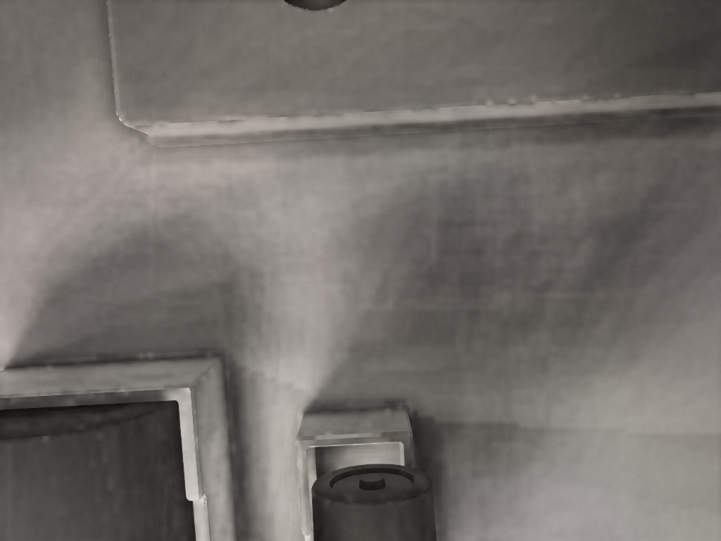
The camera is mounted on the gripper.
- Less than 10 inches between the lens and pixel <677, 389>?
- yes
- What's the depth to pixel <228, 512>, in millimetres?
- Somewhere near 108 millimetres.
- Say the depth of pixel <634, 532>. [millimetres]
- About 113 millimetres from the camera.
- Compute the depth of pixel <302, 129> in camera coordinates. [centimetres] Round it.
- Close to 11 centimetres.
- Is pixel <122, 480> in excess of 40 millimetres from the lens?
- yes
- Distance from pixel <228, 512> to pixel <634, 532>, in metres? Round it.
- Around 0.07 metres.
